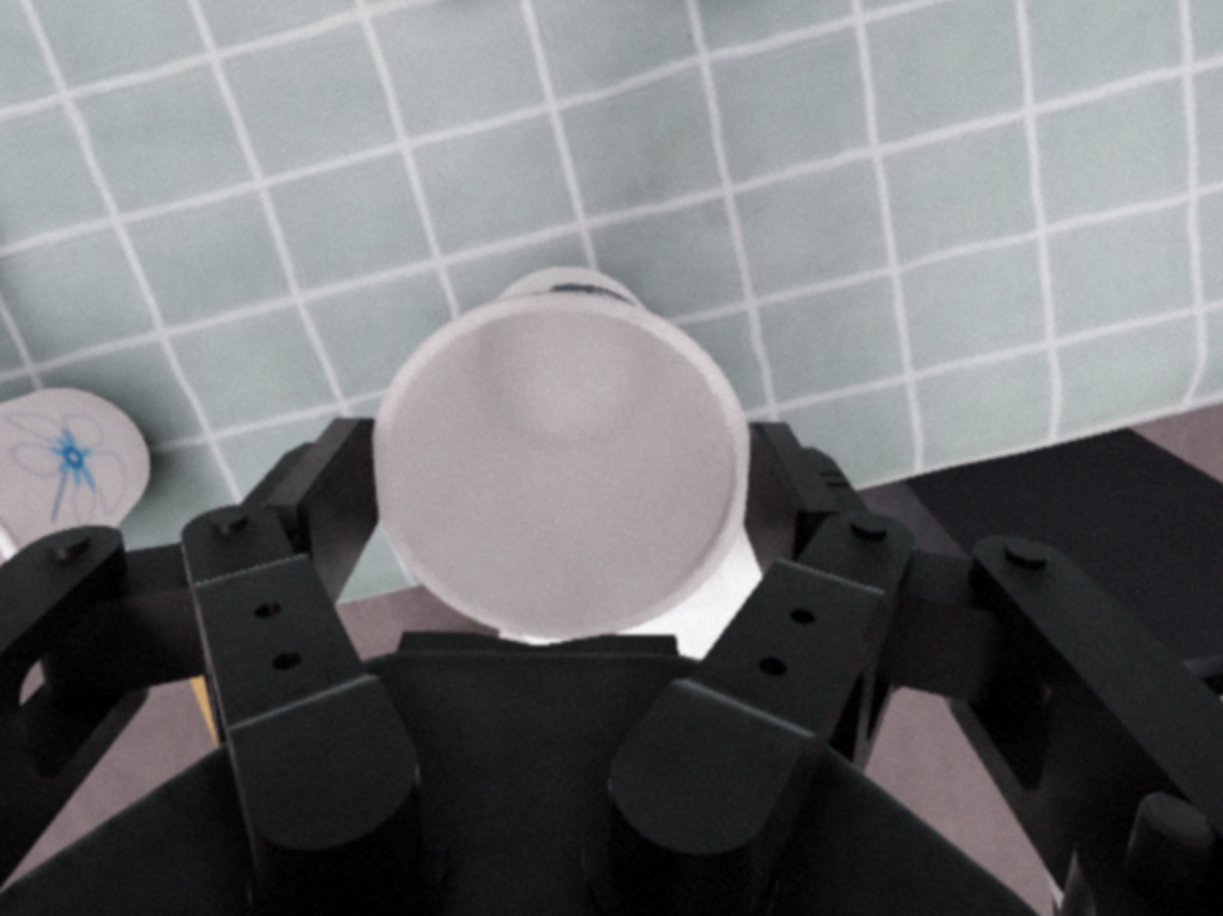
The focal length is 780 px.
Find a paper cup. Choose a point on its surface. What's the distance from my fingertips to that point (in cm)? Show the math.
Where the fingertips would meet: pixel (561, 464), depth ≈ 15.3 cm
Paper cup: pixel (552, 409), depth ≈ 22.6 cm
Forward = object depth − fingertip depth = 22.6 − 15.3 = 7.3 cm
Right of the fingertips ≈ -0.5 cm
Down from the fingertips ≈ -0.4 cm
Distance = √(forward² + right² + down²) = √(7.3² + (-0.5)² + (-0.4)²) = 7.3 cm
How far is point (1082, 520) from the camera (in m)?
0.40
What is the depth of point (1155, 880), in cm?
6.4
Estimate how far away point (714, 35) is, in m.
0.23
